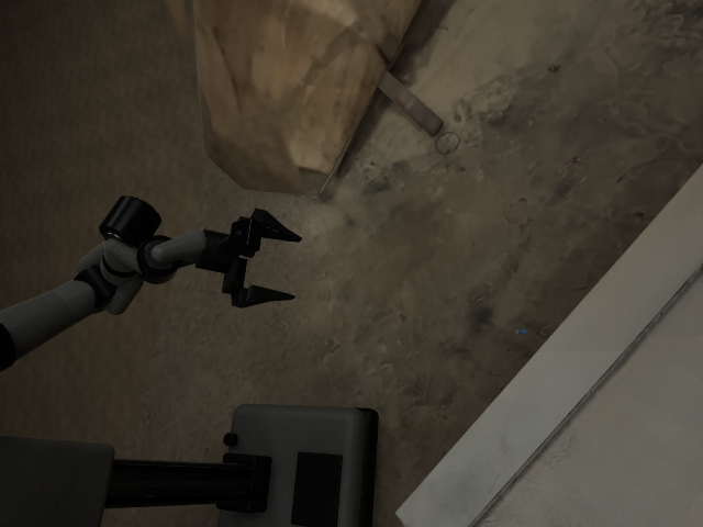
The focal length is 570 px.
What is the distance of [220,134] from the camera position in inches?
93.81

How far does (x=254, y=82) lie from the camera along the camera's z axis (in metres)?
2.278

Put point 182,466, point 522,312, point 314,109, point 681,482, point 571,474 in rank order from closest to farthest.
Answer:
point 681,482 < point 571,474 < point 182,466 < point 522,312 < point 314,109

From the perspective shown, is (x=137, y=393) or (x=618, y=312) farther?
(x=137, y=393)

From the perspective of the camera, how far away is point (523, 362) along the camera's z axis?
1.700 m

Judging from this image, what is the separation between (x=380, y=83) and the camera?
2.137m

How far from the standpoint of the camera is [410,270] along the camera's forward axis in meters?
1.972

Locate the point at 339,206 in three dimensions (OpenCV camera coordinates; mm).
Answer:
(-44, -217, 2200)

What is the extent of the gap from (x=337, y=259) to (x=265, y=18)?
3.261 feet

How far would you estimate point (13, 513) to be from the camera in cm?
93.1

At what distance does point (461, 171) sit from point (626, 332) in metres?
1.257

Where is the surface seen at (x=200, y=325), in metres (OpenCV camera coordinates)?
(-0.615, 0.253, 2.331)

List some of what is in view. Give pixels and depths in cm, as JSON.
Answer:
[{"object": "flat bar", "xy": [433, 120], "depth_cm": 207.2}]

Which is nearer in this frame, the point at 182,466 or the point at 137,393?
the point at 182,466

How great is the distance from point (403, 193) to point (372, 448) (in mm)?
896

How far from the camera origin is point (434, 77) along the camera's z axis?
2193 millimetres

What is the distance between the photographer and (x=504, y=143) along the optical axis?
6.444ft

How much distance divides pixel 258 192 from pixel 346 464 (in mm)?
1233
